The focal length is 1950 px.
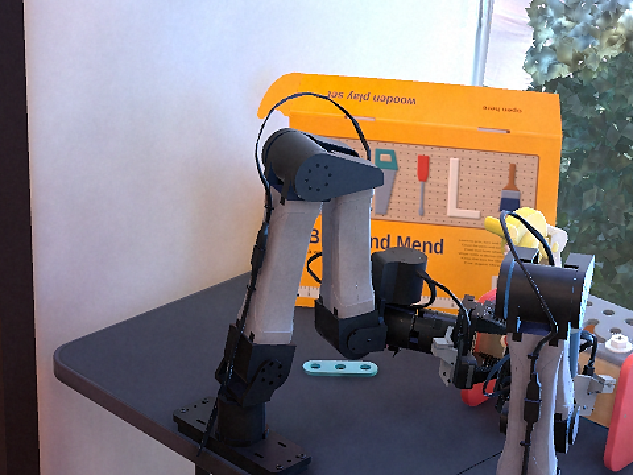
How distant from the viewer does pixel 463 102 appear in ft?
8.96

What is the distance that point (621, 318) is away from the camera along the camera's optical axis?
2.54m

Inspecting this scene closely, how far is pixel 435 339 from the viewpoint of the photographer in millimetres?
2452

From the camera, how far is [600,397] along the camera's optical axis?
247.5 cm

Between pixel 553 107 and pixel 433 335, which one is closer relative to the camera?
pixel 433 335

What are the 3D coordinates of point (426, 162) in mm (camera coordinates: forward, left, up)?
(2769, -156, 106)

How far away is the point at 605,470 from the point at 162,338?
673 mm

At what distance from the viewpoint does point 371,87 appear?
2751mm

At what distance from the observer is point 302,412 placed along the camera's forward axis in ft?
8.55

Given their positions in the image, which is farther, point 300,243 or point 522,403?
point 300,243

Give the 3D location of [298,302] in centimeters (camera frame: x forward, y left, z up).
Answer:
(288.4, 2.6, -9.6)

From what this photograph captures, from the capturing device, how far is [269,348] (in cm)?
243.0

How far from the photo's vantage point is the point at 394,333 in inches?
99.47

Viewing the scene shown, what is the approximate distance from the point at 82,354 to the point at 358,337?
0.46 meters

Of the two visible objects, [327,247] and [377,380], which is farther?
[377,380]

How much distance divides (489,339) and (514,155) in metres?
0.30

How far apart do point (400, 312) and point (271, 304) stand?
7.92 inches
